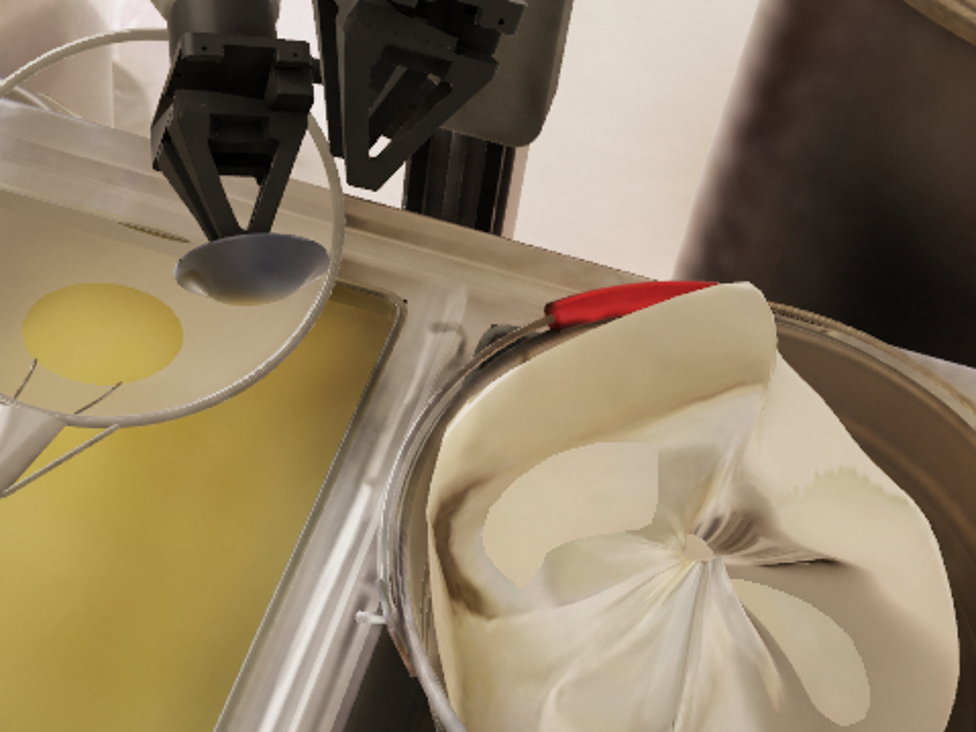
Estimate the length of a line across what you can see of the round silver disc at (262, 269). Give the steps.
Physical span ~ 7.5 cm
Edges: (175, 269), (327, 269)
Span in pixels = 327 - 175 = 152 px
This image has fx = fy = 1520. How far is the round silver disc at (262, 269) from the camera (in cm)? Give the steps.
Distance from the camera = focal length * physical span / span in pixels = 1520 * 7.5 / 152 = 75.0 cm
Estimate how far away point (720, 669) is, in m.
0.67
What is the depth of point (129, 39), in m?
0.95
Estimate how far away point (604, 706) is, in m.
0.68
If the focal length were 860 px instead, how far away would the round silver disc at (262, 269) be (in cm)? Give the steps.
Distance from the camera = focal length * physical span / span in pixels = 860 * 7.5 / 152 = 42.4 cm
